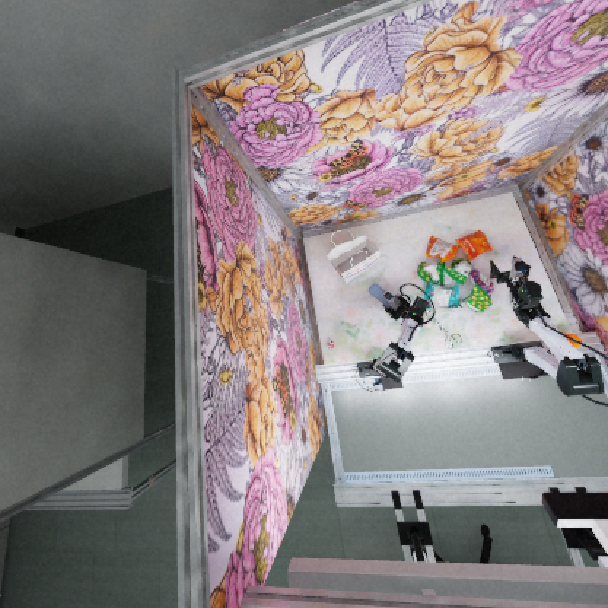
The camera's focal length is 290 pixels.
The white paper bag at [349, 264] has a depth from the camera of 1.593 m.
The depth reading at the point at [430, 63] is 0.640 m.
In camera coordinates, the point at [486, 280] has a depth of 1.400 m.
